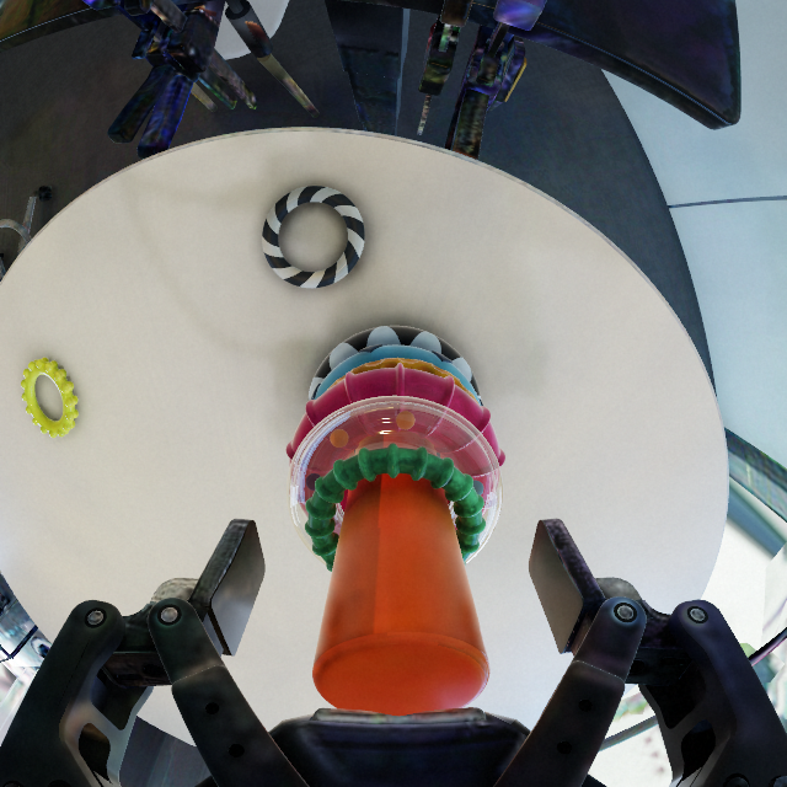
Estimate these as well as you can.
what correction lines the end effector up with the point at x=266, y=695? horizontal and vertical
Report lengths in millimeters. -> Left: 154 mm, then down: 382 mm.
For alignment with the yellow green ring seen at x=37, y=419, is a left correction of the hand required? Answer yes or no. -> Yes.
Lateral shift needed to align the end effector with the point at x=36, y=431 in millimeters? -> Left: 324 mm.
Still short of the point at x=36, y=431 after the jaws advance 70 mm straight ahead? Answer yes or no. -> Yes.
the depth at the yellow green ring seen at x=37, y=419 in millimeters? -> 252 mm.
How far forward, along the gripper's axis, is the point at x=266, y=695 from the tips of the jaws in millimeters? -> 136 mm.
Please report the left/right offset of the point at x=192, y=461 from the gripper. Report lengths in millimeters. -> Left: 149 mm.
Forward gap along the gripper's axis between gripper tips and the point at x=192, y=461 in millimeters? -> 133 mm.
